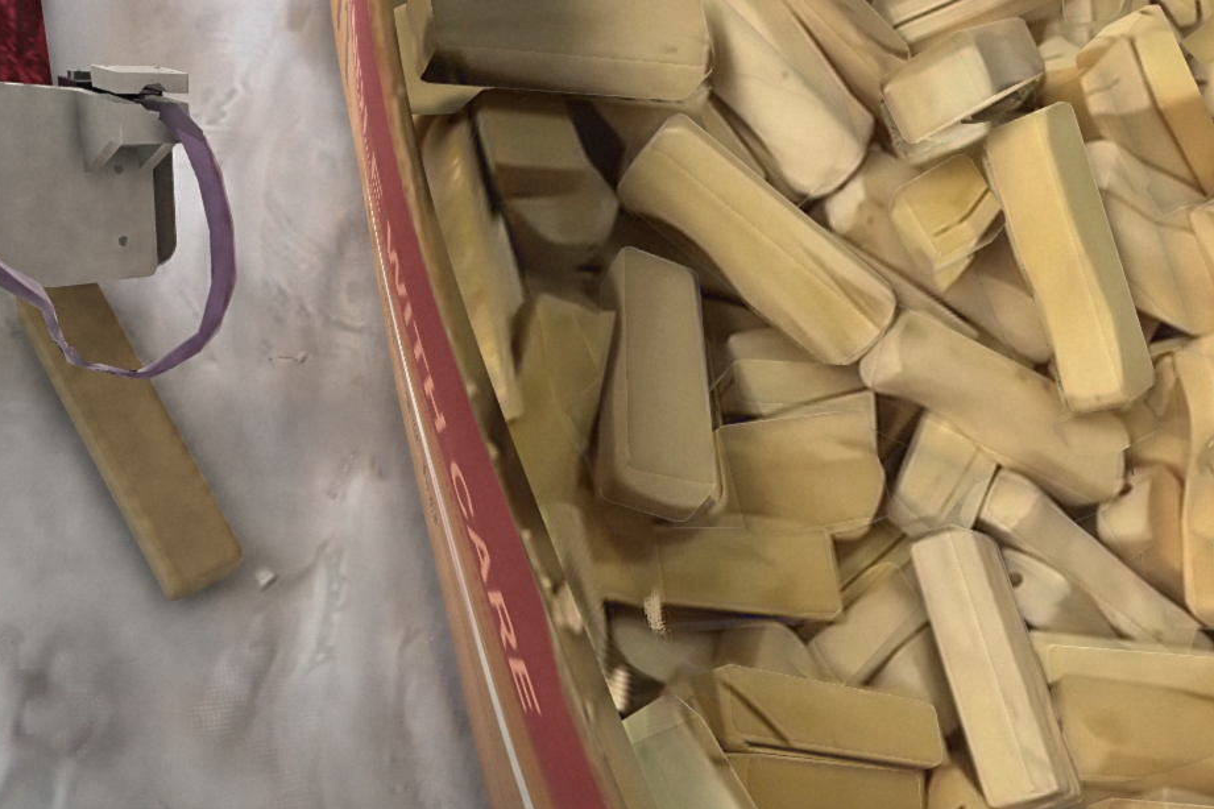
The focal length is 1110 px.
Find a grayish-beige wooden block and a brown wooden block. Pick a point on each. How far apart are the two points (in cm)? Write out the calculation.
Grayish-beige wooden block: pixel (664, 389), depth ≈ 36.3 cm
Brown wooden block: pixel (116, 409), depth ≈ 36.9 cm
Gap in the image plane ≈ 18.2 cm
Depth gap = 36.9 − 36.3 = 0.6 cm
Distance = √(gap in the image plane² + depth gap²) = √(18.2² + 0.6²) = 18.2 cm
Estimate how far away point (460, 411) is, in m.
0.242
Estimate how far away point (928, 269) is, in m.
0.414
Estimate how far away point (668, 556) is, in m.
0.367
